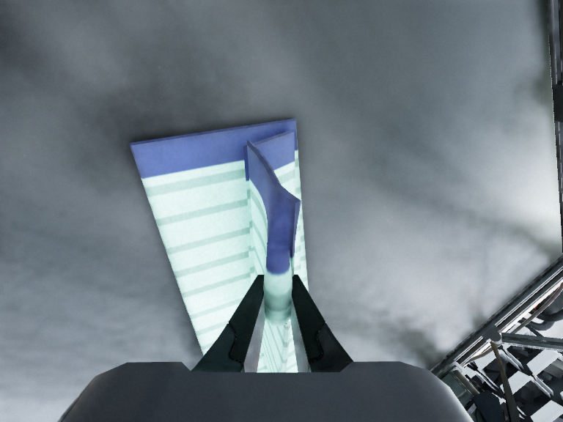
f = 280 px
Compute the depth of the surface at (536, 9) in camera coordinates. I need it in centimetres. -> 25.3 cm
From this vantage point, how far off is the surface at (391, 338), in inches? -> 18.7 in
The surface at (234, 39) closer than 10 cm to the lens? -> no
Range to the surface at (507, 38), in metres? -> 0.257 m
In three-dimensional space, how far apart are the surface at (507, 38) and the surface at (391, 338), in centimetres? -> 43.2 cm
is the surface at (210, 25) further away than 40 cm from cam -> no
